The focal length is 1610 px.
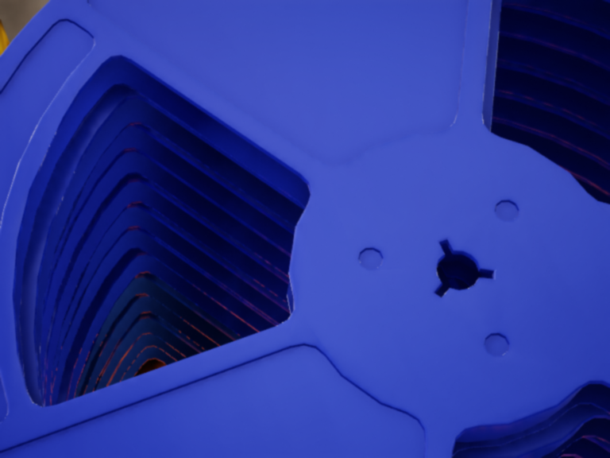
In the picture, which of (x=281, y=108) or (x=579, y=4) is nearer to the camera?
(x=281, y=108)

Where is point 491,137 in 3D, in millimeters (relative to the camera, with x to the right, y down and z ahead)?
(60, -29, 519)

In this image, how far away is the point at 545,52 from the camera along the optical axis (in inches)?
24.55

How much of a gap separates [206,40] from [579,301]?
15.0 cm

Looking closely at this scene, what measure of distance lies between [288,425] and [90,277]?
6.45 inches

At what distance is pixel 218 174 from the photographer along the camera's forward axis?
0.549 m

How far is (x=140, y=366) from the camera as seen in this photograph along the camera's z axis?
2.398 ft

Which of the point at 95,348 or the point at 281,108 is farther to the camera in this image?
the point at 95,348

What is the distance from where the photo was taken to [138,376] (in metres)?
0.473

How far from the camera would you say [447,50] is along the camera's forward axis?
53.6cm

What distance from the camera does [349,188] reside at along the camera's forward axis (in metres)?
0.507

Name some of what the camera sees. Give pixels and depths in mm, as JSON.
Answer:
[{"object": "blue spool", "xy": [51, 215], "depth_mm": 519}]

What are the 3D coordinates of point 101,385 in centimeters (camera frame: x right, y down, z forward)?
(-8.7, 6.6, 68.6)

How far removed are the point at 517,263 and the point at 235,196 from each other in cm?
11.5

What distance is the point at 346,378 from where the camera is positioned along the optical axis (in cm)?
47.6

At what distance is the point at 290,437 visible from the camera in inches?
18.37

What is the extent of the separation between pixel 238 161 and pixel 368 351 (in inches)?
3.47

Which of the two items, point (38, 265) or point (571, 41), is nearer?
point (38, 265)
